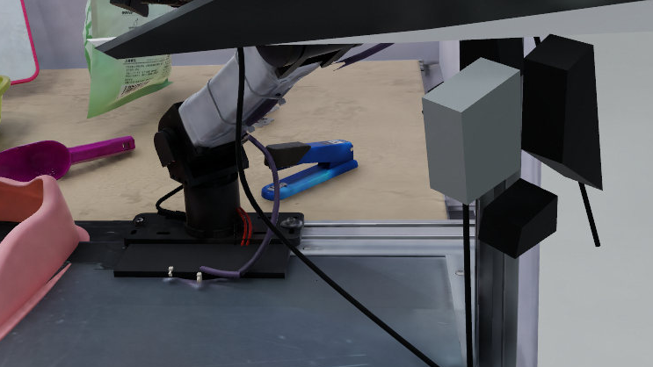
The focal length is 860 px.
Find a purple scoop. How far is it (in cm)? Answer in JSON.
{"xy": [10, 162], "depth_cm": 116.1}
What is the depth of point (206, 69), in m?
1.680
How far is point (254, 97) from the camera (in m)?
0.816
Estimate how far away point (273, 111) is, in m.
1.409
